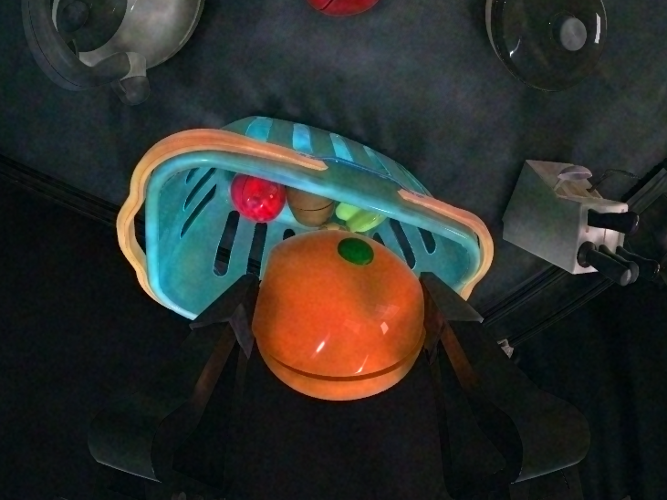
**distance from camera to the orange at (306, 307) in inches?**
Estimated at 3.3 inches.

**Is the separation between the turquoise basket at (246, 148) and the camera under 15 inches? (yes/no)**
Yes

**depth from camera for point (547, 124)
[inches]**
It's roughly 10.5 inches from the lens.

